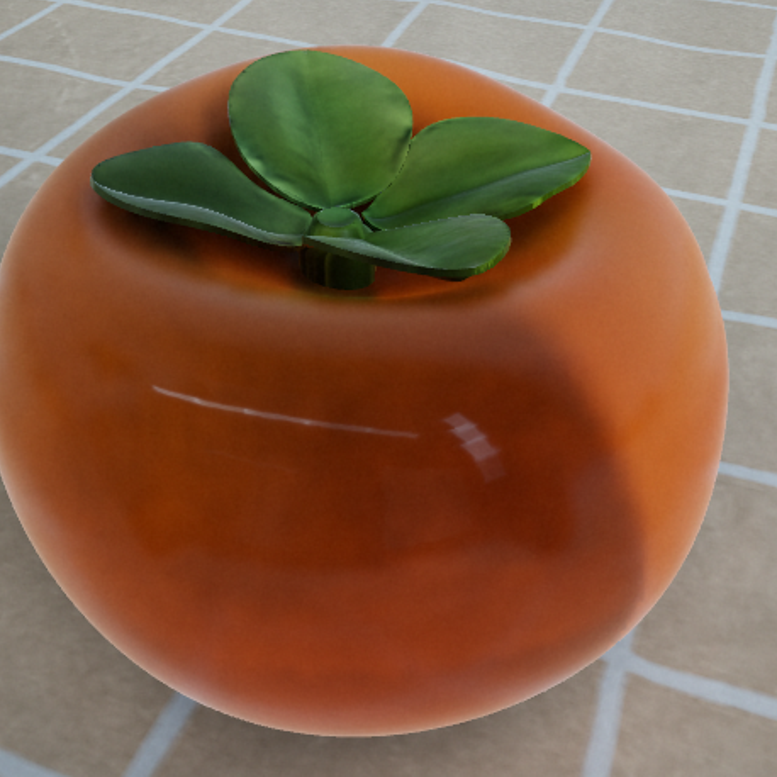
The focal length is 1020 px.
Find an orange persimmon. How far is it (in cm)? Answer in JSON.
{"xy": [206, 382], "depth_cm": 7.9}
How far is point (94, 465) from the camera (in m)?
0.083
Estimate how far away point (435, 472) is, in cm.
7.7
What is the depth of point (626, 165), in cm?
11.4
